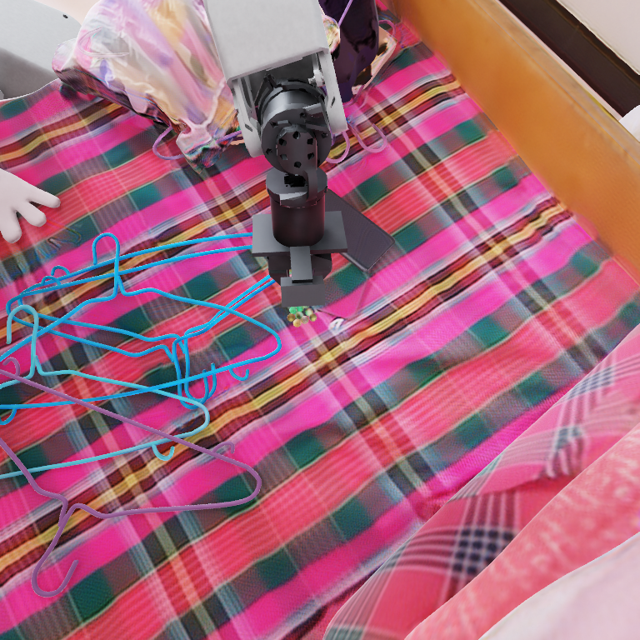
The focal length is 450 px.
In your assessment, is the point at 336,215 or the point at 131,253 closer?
the point at 336,215

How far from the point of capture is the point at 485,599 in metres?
0.330

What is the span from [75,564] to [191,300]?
357 mm

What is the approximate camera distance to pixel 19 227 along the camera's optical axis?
2.283ft

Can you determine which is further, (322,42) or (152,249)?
(152,249)

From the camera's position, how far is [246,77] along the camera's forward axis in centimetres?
42.8

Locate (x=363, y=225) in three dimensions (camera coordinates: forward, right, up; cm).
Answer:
(71.1, 6.9, 14.9)

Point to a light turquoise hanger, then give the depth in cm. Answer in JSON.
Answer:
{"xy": [37, 363], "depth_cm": 61.3}

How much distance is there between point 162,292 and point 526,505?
0.521 meters

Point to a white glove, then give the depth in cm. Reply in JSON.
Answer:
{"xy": [17, 191], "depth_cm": 71.1}

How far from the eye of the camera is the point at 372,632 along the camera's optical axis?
41.4 cm

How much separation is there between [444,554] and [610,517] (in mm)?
168

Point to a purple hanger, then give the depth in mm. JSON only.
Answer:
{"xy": [15, 458], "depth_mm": 576}

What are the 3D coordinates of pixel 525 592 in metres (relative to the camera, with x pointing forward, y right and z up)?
(0.315, 0.143, -0.191)

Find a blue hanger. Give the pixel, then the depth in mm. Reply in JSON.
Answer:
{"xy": [115, 292], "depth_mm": 647}

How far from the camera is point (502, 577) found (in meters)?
0.341

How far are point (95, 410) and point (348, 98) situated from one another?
24.95 inches

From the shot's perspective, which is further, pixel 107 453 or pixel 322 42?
pixel 107 453

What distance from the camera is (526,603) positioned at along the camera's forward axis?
0.238m

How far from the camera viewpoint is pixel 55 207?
714mm

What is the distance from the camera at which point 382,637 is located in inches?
15.87
